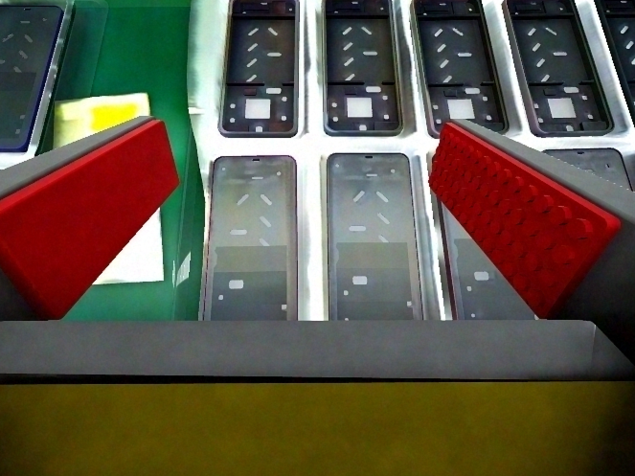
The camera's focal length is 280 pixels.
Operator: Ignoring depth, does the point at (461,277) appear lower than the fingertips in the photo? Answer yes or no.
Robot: Yes
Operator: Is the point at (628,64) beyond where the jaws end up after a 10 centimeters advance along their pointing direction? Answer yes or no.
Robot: Yes
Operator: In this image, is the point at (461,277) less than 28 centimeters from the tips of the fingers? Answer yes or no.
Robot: Yes
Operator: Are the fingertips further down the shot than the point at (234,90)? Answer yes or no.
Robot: Yes
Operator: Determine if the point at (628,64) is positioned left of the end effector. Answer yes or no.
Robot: No
